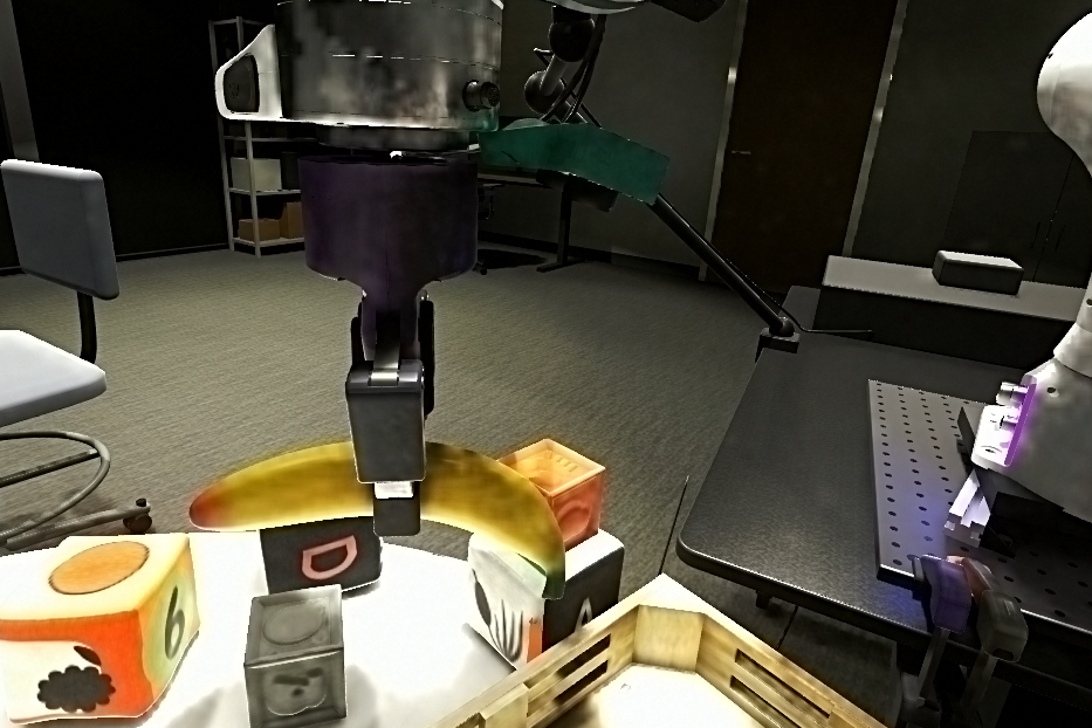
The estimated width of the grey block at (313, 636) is 2.1 inches.
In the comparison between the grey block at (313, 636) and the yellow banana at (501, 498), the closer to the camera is the yellow banana.
